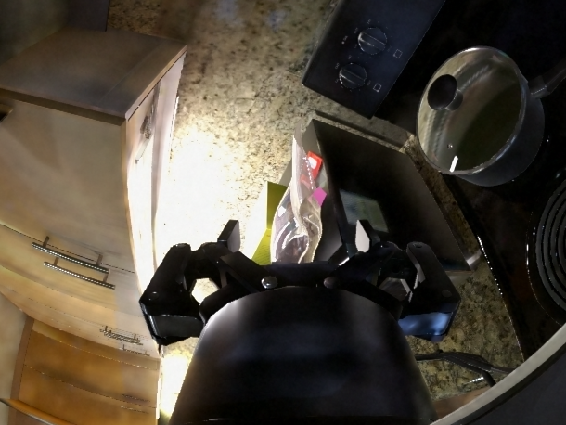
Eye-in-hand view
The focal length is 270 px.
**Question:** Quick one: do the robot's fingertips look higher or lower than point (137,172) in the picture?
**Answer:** Lower.

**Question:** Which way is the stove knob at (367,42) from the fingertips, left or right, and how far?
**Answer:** 114 mm to the right.

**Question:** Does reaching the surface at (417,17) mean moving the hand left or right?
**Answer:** Right.

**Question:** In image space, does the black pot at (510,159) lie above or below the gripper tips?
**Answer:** Above.

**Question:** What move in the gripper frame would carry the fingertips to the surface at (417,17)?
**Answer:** 197 mm to the right / 253 mm up / 227 mm forward.

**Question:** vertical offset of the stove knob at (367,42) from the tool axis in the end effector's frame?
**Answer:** 202 mm up.

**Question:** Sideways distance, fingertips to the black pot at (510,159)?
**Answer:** 270 mm to the right.

